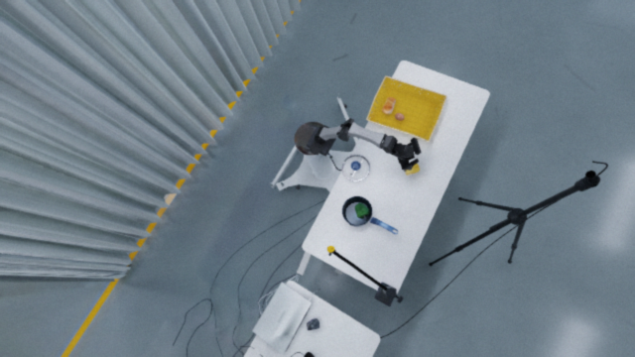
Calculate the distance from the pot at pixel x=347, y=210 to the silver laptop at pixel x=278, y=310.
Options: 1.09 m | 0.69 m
0.69 m
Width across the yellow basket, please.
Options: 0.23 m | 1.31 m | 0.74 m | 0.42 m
0.42 m
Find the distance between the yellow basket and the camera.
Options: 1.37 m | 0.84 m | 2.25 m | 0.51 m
2.25 m
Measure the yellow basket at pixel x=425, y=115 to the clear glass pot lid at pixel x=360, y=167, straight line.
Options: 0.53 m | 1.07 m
0.53 m
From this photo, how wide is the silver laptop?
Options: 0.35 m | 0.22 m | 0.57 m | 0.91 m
0.22 m
